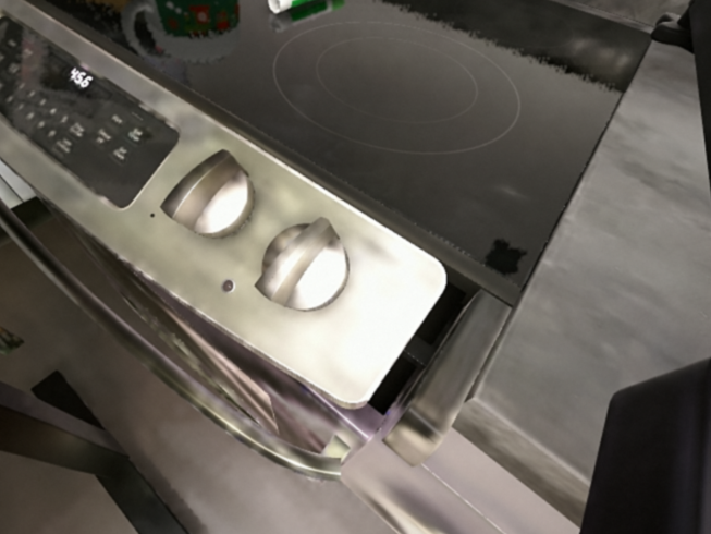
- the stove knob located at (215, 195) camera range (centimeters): 21
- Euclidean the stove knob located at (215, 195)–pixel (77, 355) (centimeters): 113
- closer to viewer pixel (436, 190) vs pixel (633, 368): pixel (633, 368)
